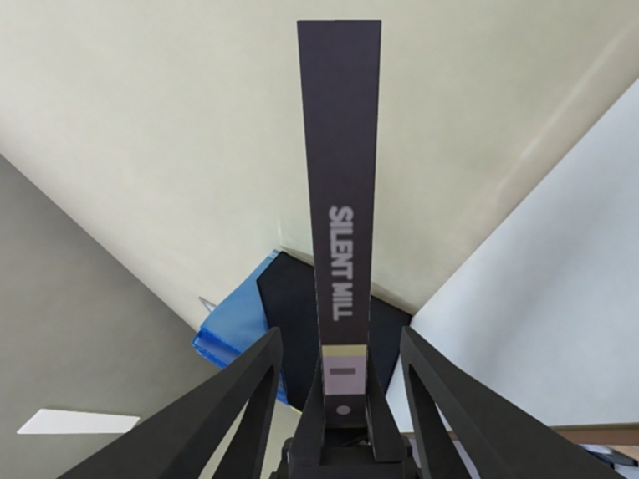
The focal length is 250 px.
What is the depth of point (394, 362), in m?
0.484
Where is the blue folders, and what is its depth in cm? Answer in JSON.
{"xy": [237, 333], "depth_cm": 45.6}
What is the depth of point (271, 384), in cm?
9.4
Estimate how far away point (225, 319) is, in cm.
46.2
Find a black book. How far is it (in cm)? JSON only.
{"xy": [334, 49], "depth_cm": 8.2}
